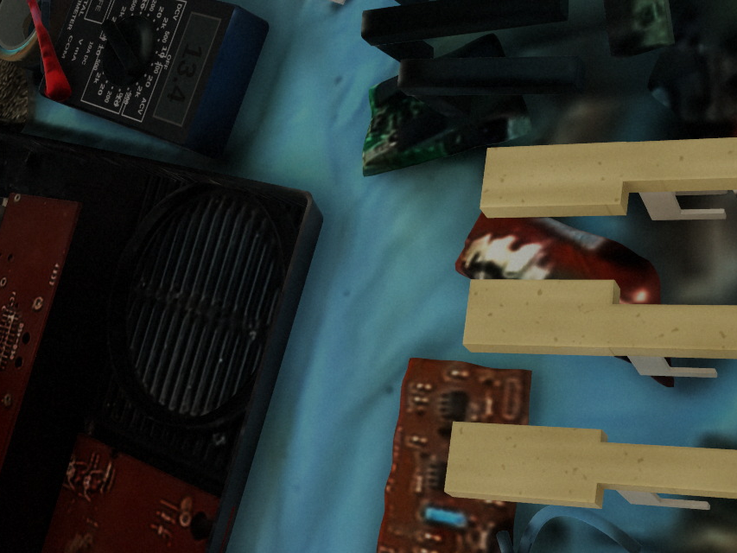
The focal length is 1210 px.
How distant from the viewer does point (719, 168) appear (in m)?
0.35

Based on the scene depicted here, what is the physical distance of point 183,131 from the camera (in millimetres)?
505

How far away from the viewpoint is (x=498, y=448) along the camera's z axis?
343 millimetres

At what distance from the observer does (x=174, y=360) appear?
1.668ft

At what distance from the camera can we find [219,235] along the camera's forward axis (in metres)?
0.51

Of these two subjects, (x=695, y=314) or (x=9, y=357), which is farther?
(x=9, y=357)

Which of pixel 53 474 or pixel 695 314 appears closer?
pixel 695 314

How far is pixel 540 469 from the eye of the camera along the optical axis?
336 mm

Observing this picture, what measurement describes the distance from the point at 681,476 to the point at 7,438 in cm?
31.8

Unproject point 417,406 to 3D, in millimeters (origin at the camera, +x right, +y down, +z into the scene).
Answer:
(17, 46, 424)

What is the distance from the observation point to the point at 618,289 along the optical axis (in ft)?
1.15

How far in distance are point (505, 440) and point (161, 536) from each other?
197 millimetres

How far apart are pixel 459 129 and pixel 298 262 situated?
0.265 feet

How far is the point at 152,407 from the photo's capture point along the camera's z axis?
0.51 metres

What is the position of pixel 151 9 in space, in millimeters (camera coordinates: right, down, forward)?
(-96, -117, 534)

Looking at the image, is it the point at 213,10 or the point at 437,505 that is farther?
the point at 213,10

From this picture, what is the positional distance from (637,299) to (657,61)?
8.0cm
